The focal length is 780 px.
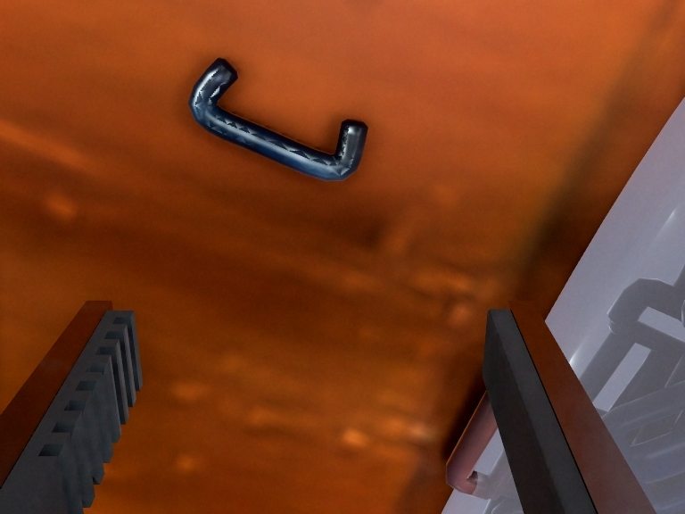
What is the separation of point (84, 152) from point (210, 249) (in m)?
0.027

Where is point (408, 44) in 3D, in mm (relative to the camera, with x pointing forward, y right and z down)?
(123, 10, -33)

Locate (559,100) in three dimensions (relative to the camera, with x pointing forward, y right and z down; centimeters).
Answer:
(12.6, 3.5, -2.5)

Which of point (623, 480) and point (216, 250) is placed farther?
point (216, 250)

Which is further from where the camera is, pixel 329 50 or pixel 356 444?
pixel 356 444

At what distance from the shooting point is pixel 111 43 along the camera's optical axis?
4.90 inches

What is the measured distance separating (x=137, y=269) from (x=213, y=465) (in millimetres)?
45

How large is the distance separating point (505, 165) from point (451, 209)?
0.012 meters

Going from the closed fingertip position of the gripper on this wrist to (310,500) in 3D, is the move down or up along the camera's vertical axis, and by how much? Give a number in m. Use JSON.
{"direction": "down", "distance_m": 0.038}

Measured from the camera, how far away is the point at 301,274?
0.460 ft

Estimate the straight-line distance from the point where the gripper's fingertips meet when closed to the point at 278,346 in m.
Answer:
0.035

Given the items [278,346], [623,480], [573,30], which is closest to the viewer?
[623,480]

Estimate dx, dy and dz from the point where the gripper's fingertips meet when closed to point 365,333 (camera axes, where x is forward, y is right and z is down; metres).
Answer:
(0.032, 0.009, 0.002)

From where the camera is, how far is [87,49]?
0.125 m

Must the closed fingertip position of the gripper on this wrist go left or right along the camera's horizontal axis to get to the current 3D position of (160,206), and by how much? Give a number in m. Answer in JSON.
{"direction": "left", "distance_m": 0.027}

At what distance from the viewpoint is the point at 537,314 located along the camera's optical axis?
0.108 metres

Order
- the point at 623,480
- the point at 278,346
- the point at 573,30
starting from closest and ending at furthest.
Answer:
the point at 623,480, the point at 573,30, the point at 278,346

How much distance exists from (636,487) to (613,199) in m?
0.068

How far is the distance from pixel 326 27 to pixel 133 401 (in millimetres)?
63

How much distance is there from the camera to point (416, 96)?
126mm

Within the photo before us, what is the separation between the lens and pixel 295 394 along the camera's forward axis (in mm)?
151

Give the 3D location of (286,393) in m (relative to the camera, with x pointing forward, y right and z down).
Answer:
(0.151, -0.011, 0.026)

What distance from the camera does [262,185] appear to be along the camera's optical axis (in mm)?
133

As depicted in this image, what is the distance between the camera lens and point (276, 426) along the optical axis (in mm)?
154

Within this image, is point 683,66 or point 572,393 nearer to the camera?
point 572,393

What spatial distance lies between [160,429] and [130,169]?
0.177 ft

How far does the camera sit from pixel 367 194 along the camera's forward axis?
13.4cm
